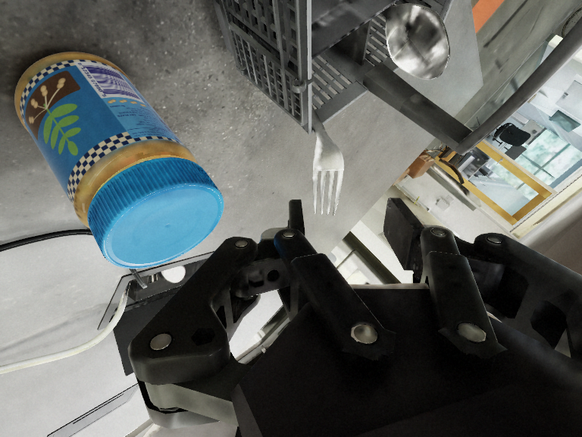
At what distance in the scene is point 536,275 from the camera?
0.325ft

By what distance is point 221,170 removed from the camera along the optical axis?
1.316 feet

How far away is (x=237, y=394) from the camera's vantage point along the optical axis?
0.07 m

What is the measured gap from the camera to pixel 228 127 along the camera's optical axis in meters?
0.35

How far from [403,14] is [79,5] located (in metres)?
0.20

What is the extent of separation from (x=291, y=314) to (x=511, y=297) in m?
0.08

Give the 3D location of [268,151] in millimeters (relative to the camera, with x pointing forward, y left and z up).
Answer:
(443, 32, 96)

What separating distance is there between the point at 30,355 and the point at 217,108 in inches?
16.42

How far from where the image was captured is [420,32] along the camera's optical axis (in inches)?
7.84

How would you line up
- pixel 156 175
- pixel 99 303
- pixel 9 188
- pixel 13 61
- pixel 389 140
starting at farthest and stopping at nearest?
pixel 389 140
pixel 99 303
pixel 9 188
pixel 13 61
pixel 156 175

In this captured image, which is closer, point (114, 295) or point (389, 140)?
point (114, 295)

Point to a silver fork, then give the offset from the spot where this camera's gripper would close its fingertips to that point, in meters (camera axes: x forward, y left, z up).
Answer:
(325, 147), offset (0.061, 0.003, 0.050)

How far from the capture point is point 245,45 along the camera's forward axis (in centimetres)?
21.8

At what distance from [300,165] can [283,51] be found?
362 mm

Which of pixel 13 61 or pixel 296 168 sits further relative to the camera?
pixel 296 168

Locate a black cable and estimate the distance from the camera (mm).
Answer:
(84, 231), 312 mm

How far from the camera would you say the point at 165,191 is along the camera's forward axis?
0.16m

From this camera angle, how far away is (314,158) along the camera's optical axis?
9.14 inches

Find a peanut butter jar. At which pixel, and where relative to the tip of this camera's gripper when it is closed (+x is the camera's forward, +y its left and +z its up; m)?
(50,100), offset (0.006, 0.165, 0.064)

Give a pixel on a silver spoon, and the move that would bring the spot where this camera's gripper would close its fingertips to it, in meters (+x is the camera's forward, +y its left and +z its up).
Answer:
[414, 53], offset (0.036, -0.054, 0.106)

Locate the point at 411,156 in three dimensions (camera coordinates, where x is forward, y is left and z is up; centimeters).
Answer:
(107.6, -41.9, 21.4)

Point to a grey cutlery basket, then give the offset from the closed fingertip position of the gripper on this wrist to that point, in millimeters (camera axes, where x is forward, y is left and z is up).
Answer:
(342, 36), offset (17, -3, 107)
